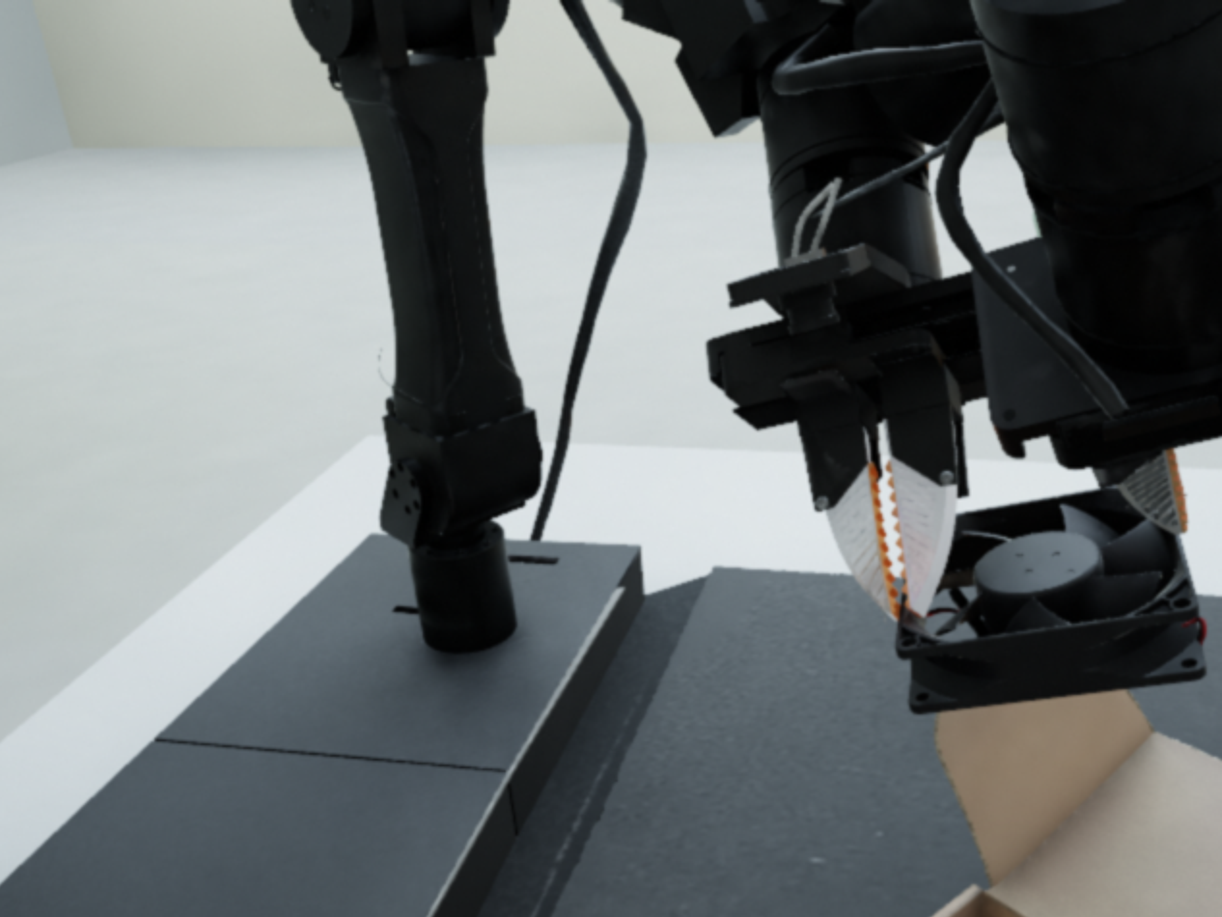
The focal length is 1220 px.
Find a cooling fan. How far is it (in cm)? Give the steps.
Location: (1049, 589)
Edge pixels: (899, 614), (1190, 578)
Size in pixels = sqrt((1190 - 899)**2 + (614 - 578)**2) = 293 px
True size ~ 9.3 cm
Distance from the camera = focal length * true size / size in pixels = 1220 * 9.3 / 293 = 38.7 cm
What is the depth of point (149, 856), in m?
0.614
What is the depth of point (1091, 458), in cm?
31.2
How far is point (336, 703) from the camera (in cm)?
72.9
